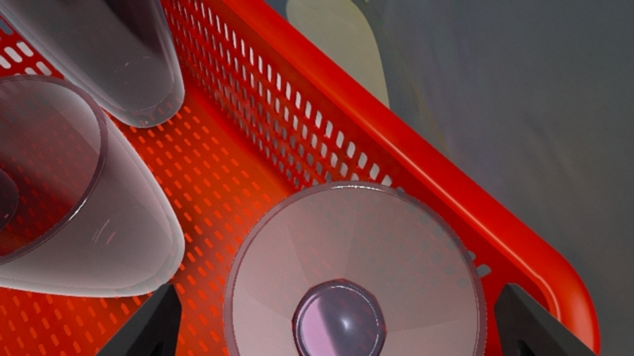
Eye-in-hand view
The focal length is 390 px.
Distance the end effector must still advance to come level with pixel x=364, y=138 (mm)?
approx. 67 millimeters
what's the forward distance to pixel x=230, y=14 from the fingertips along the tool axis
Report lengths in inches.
approx. 5.1 inches
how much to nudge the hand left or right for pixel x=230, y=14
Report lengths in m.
0.049 meters left
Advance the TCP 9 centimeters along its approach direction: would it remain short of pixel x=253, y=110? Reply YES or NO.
YES
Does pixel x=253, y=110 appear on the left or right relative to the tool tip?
left
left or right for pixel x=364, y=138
right
